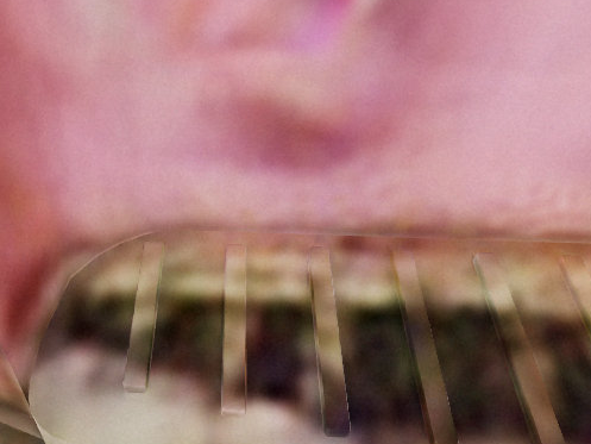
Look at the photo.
Depth estimate for the spot at x=184, y=262, please.
=> 15.0 centimetres
What is the true 3D distance from the spot at x=249, y=433 to the spot at x=184, y=262?
=> 4.5 centimetres
How far away does the spot at x=10, y=174 sit from the point where this was shot?
=> 10.4 centimetres
